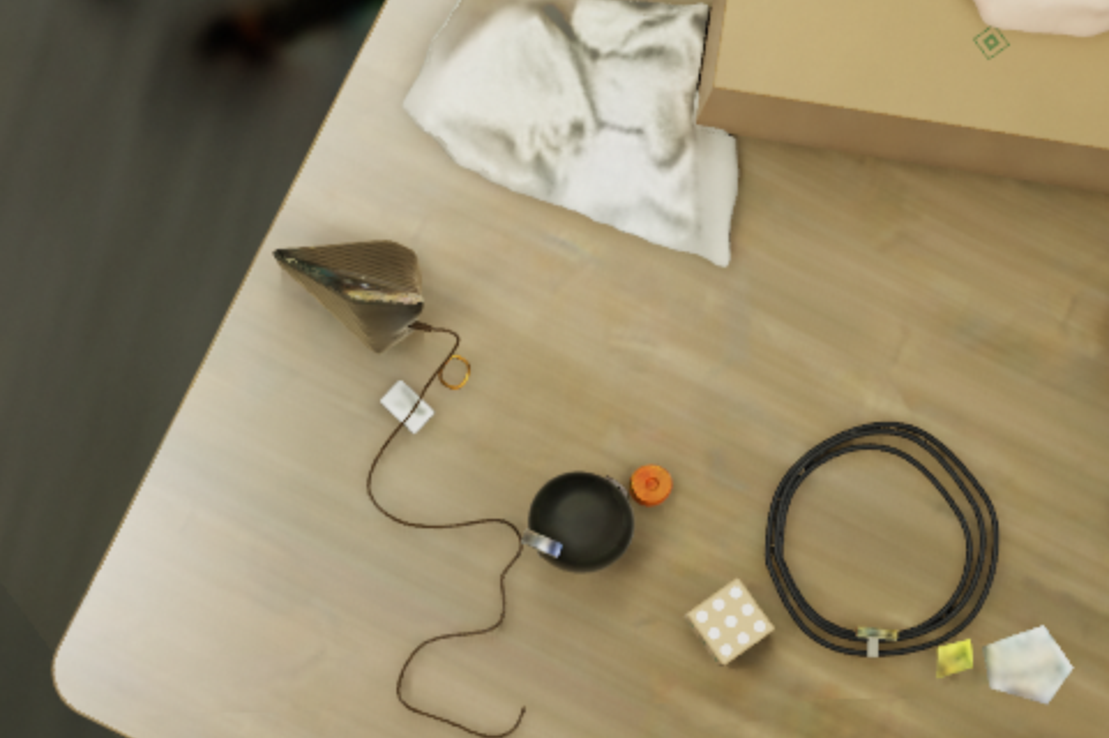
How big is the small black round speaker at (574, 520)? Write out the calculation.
Real size ≈ 9.4 cm
Edge pixels: (530, 509), (633, 535)
Size in pixels = √((633 − 530)² + (535 − 509)²) = 106 px
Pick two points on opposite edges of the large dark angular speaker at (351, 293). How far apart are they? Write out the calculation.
Real size ≈ 8.5 cm
Edge pixels: (347, 242), (355, 336)
Size in pixels = √((355 − 347)² + (336 − 242)²) = 94 px
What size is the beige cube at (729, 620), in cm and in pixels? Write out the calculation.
Real size ≈ 6.0 cm
Edge pixels: (700, 642), (755, 603)
Size in pixels = √((755 − 700)² + (642 − 603)²) = 67 px
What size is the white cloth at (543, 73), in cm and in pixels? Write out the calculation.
Real size ≈ 29.1 cm
Edge pixels: (436, 33), (734, 144)
Size in pixels = √((734 − 436)² + (144 − 33)²) = 318 px
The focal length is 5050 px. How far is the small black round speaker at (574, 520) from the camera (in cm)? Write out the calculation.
Distance = focal length × real size / size in pixels = 5050 × 9.4 / 106 = 447.8 cm
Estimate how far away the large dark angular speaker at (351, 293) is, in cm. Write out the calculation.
Distance = focal length × real size / size in pixels = 5050 × 8.5 / 94 = 456.6 cm
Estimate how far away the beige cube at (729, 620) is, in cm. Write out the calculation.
Distance = focal length × real size / size in pixels = 5050 × 6.0 / 67 = 452.2 cm
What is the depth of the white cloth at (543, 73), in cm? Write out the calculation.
Distance = focal length × real size / size in pixels = 5050 × 29.1 / 318 = 462.1 cm
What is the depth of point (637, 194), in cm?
459.9
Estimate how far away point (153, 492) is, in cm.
457.6
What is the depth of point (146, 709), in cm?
455.3
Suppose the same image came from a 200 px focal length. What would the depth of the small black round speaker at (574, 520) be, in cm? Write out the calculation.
Distance = focal length × real size / size in pixels = 200 × 9.4 / 106 = 17.7 cm
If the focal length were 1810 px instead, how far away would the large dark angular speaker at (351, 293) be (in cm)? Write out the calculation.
Distance = focal length × real size / size in pixels = 1810 × 8.5 / 94 = 163.7 cm
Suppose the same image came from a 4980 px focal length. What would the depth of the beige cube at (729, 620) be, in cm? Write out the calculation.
Distance = focal length × real size / size in pixels = 4980 × 6.0 / 67 = 446.0 cm
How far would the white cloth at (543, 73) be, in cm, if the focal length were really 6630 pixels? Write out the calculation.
Distance = focal length × real size / size in pixels = 6630 × 29.1 / 318 = 606.7 cm
